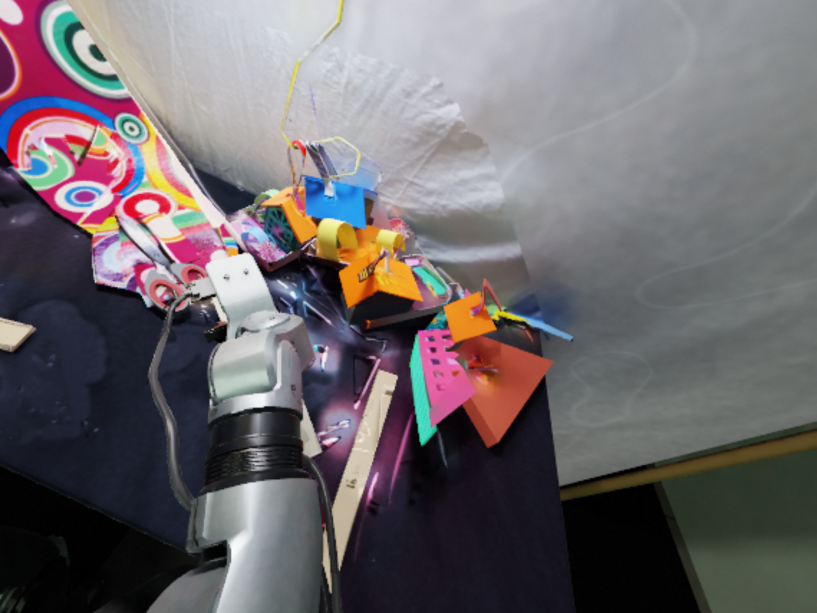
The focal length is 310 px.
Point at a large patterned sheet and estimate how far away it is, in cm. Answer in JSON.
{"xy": [52, 137], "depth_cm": 52.9}
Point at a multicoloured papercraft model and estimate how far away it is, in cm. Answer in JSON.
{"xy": [259, 223], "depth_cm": 58.2}
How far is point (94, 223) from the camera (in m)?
0.495
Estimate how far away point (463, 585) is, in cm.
33.9
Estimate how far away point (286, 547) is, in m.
0.150
